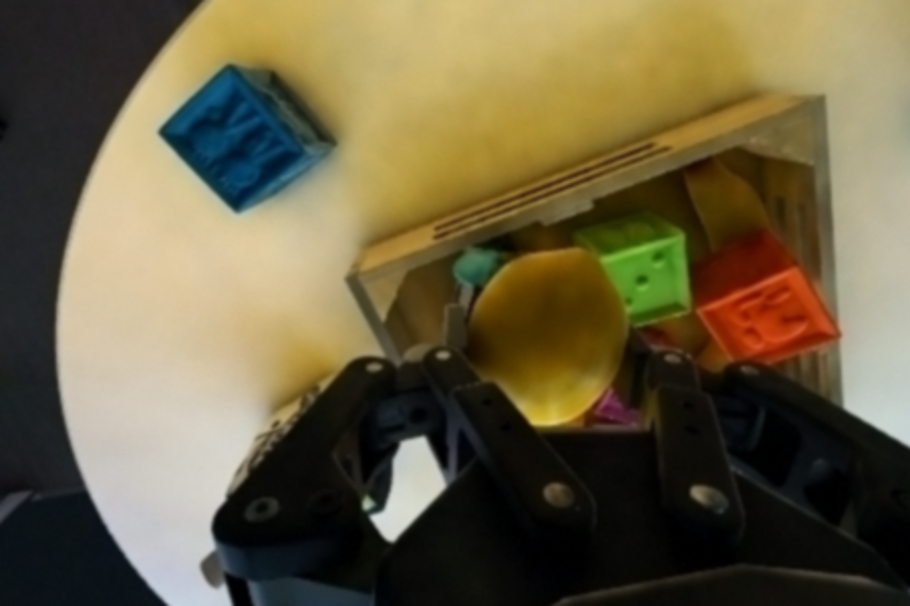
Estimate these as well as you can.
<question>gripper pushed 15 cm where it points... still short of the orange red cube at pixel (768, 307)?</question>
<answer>no</answer>
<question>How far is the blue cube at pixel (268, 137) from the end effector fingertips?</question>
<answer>17.3 cm</answer>
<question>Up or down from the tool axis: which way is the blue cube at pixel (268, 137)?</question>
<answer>up</answer>
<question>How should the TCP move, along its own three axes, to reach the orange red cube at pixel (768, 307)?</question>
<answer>14.2 cm to the right, 2.0 cm down, 6.7 cm forward</answer>
